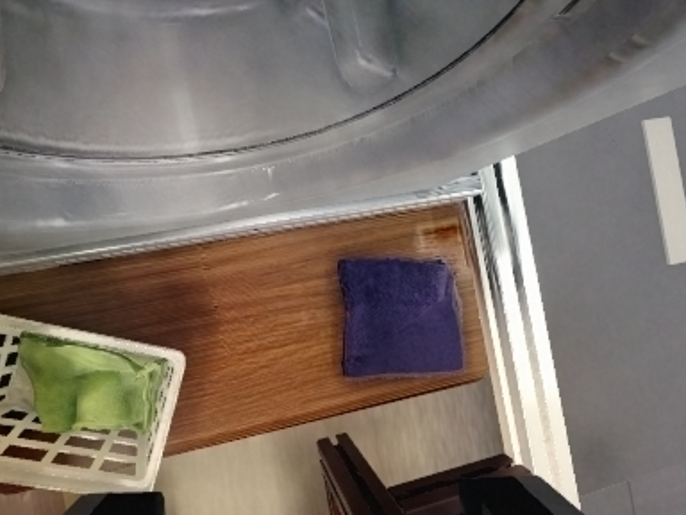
Q: How far away from the viewer does the washing machine seen at (461, 131) sit?
A. 21 centimeters B. 9 centimeters
A: A
Q: What is the distance between the camera and the purple cloth seen at (411, 299)?
A. 72 centimeters B. 19 centimeters C. 140 centimeters D. 37 centimeters
A: D
Q: Depth to the green cloth seen at (56, 378), please.
A. 251 centimeters B. 59 centimeters C. 29 centimeters D. 122 centimeters
A: C
Q: Determine whether the surface at (633, 467) is located at a distance greater than 27 centimeters from the camera.
A. No B. Yes
A: B
Q: Looking at this photo, what's the depth of the surface at (40, 481)?
A. 24 centimeters B. 11 centimeters C. 50 centimeters
A: A
Q: Which is closer to the camera if you compare the surface at (74, 308) and the surface at (118, 226)?
A. the surface at (74, 308) B. the surface at (118, 226)
A: B
Q: distance from camera to the surface at (483, 49)?
A. 17 centimeters B. 49 centimeters C. 83 centimeters D. 29 centimeters
A: A
Q: please estimate depth for the surface at (488, 113)
A. 9 centimeters B. 4 centimeters C. 19 centimeters
A: C
